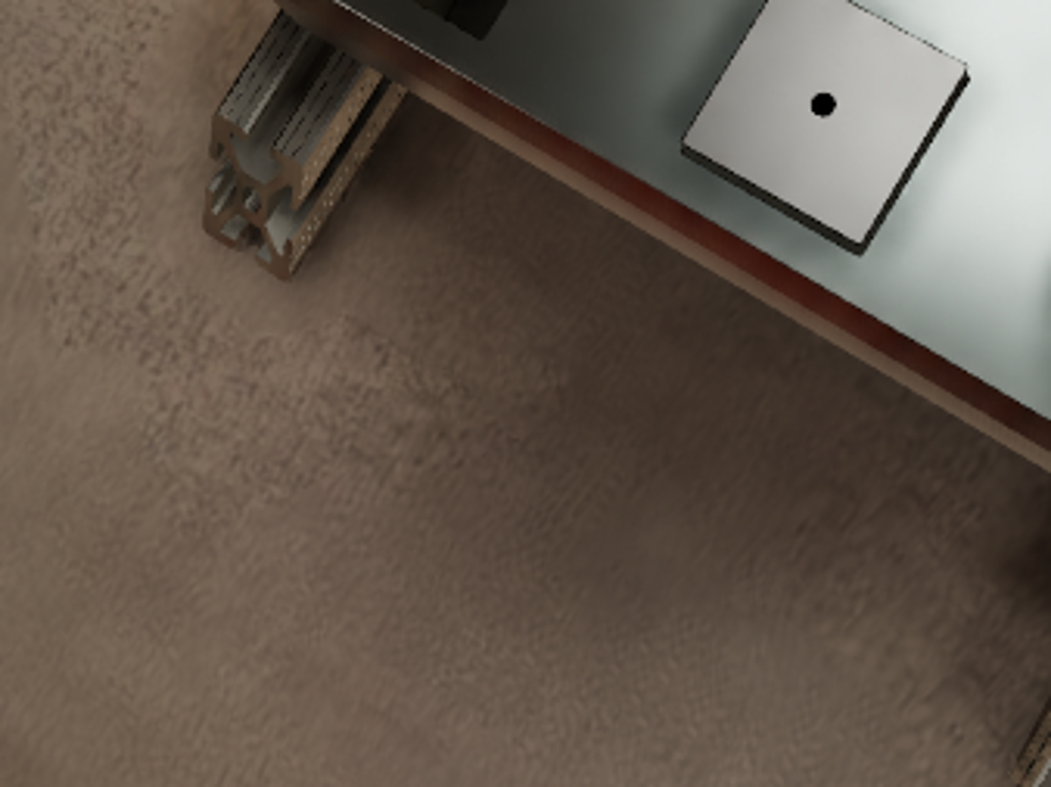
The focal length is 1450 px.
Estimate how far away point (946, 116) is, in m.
0.264
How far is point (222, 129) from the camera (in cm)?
32.2
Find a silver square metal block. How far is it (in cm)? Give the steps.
Pixel: (847, 153)
Opposite edges: (769, 204), (879, 16)
Apparent span = sqrt((879 - 769)^2 + (204 - 16)^2) = 218 px
Real span ≈ 3.9 cm
Depth = focal length * real span / apparent span = 1450 * 3.9 / 218 = 25.9 cm
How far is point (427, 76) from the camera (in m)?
0.279
